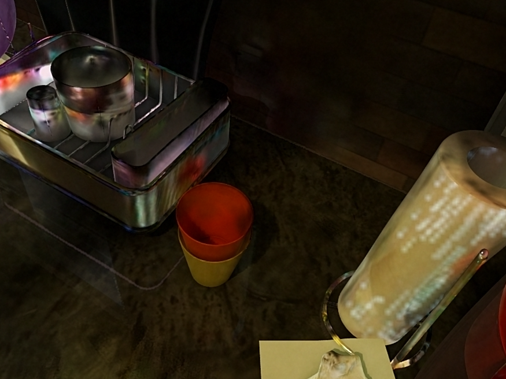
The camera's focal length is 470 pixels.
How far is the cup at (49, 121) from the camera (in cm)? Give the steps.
Physical size ≈ 8.3 cm
Opposite edges: (38, 85), (56, 141)
Size in the image = √((56 − 38)² + (141 − 85)²) = 59 px
Depth = focal length × physical size ÷ size in the image = 470 × 8.3 ÷ 59 = 66.1 cm
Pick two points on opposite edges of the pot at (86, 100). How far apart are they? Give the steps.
Physical size ≈ 14.3 cm
Opposite edges: (89, 45), (95, 142)
Size in the image = √((95 − 89)² + (142 − 45)²) = 97 px
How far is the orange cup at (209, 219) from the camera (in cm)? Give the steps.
Physical size ≈ 8.6 cm
Opposite edges: (177, 203), (245, 237)
Size in the image = √((245 − 177)² + (237 − 203)²) = 76 px
Depth = focal length × physical size ÷ size in the image = 470 × 8.6 ÷ 76 = 53.2 cm
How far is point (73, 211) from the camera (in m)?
0.656
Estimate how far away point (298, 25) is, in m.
0.641
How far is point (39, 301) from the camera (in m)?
0.560
